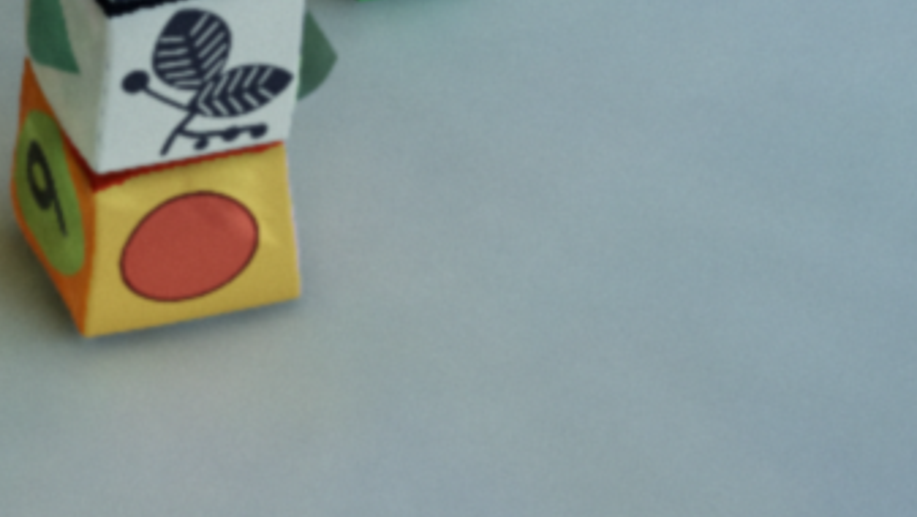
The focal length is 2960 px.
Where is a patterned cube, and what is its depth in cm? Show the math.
Pixel: (262, 36)
Edge pixels: (24, 22), (304, 97)
Span in the image = √((304 - 24)² + (97 - 22)²) = 290 px
Physical span ≈ 10.4 cm
Distance = focal length × physical span / span in the image = 2960 × 10.4 / 290 = 106.2 cm
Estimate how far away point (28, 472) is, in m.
1.061
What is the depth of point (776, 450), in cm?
110.1
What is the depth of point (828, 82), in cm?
126.2
